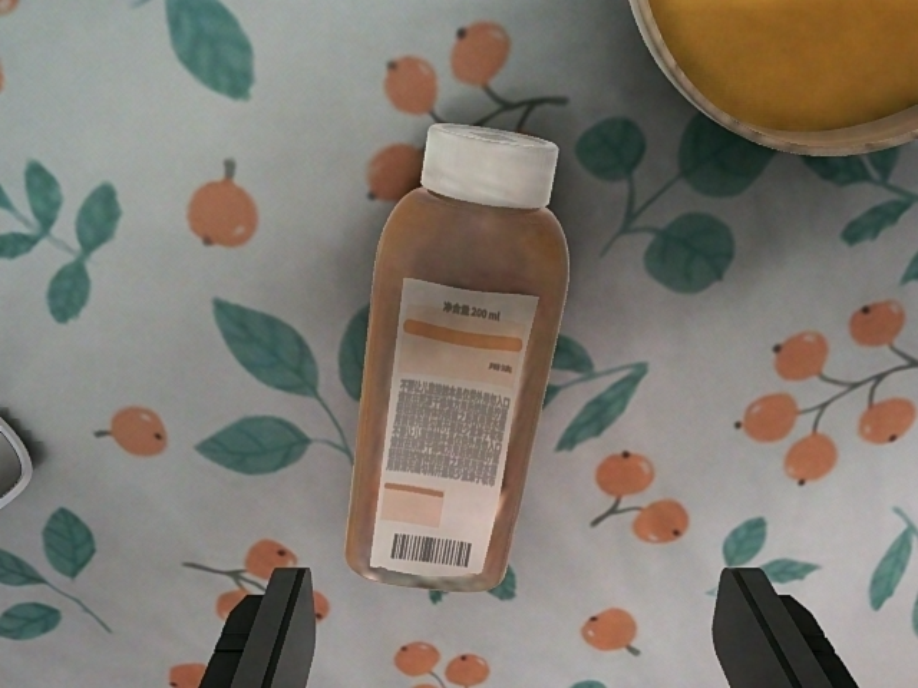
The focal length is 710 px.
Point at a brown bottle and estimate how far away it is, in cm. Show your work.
Position in the image: (453, 519)
Opposite edges: (363, 378), (541, 408)
Apparent span = sqrt((541 - 363)^2 + (408 - 378)^2) = 181 px
True span ≈ 6.1 cm
Distance = focal length * true span / apparent span = 710 * 6.1 / 181 = 23.9 cm
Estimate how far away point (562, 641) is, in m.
0.324
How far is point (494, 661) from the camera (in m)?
0.329
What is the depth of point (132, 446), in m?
0.285
